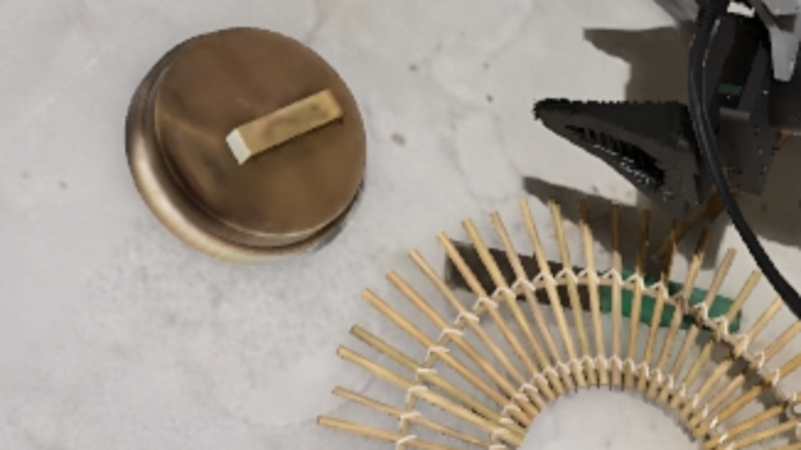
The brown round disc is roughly 4.6 inches across.
